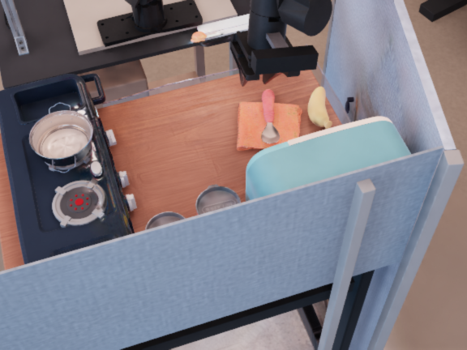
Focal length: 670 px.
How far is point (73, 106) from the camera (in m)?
1.184
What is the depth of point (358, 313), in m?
1.316
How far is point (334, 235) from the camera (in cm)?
96.7
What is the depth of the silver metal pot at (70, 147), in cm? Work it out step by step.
Physical size ≈ 9.9 cm
Opposite edges: (42, 158), (83, 115)
Apparent size = √((83 - 42)² + (158 - 115)²) = 59 px
Distance from the camera = focal length × physical size / apparent size = 670 × 9.9 / 59 = 112.4 cm
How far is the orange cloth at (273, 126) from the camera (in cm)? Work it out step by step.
Physical size ≈ 10.5 cm
Opposite edges: (238, 126), (299, 126)
Apparent size = 299 - 238 = 61 px
Distance from the camera = focal length × physical size / apparent size = 670 × 10.5 / 61 = 115.3 cm
